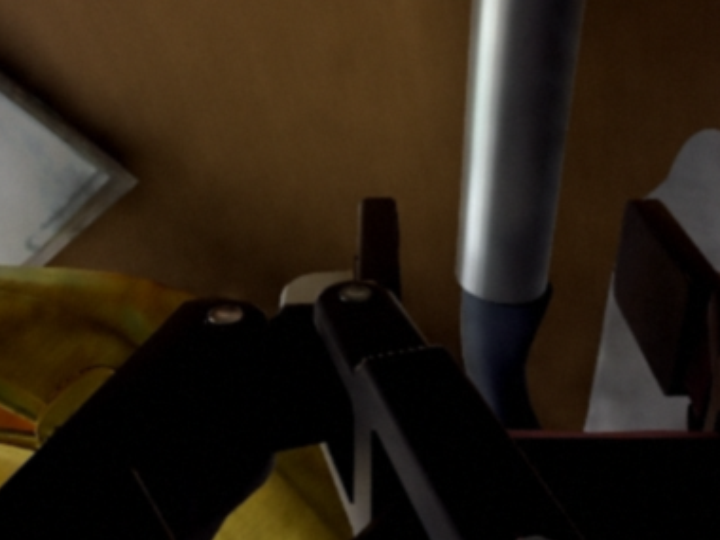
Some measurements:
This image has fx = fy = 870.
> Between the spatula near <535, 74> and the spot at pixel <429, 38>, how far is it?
From the spot at pixel <429, 38> to the spatula near <535, 74> it is 41 millimeters.
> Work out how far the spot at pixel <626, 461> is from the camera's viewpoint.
Seen from the camera, the spot at pixel <626, 461> lies at a depth of 98 millimeters.
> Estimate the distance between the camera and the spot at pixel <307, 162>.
Looking through the camera, the spot at pixel <307, 162> is about 234 millimeters away.
